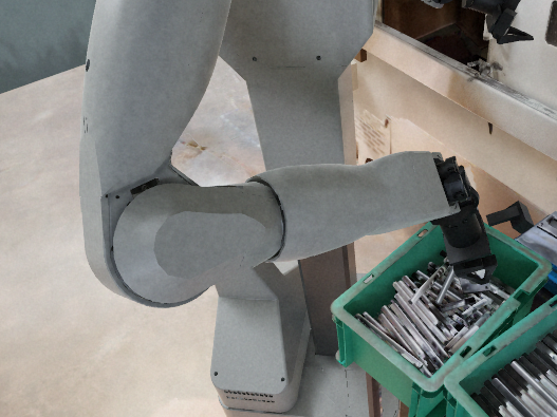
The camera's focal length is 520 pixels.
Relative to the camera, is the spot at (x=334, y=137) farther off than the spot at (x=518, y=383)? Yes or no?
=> yes
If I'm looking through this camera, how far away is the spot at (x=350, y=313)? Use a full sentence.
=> Measured from the camera, the spot at (x=350, y=313) is 85.8 cm away.
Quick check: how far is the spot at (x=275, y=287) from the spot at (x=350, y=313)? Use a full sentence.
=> Measured in 3D, the distance from the spot at (x=275, y=287) to the spot at (x=350, y=313) is 55.3 cm.
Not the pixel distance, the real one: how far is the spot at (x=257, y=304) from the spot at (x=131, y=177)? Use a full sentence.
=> The real-world distance between the spot at (x=257, y=304) and the spot at (x=131, y=177) is approximately 99.4 cm.
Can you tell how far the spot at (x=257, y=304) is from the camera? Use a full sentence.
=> The estimated depth of the spot at (x=257, y=304) from the camera is 140.1 cm.
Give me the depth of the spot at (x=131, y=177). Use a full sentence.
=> The photo places the spot at (x=131, y=177) at a depth of 45.1 cm.
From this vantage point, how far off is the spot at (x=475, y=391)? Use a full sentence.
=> The photo places the spot at (x=475, y=391) at a depth of 75.9 cm.
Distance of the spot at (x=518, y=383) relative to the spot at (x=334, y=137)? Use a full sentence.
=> The actual distance between the spot at (x=334, y=137) and the spot at (x=518, y=383) is close to 49.4 cm.
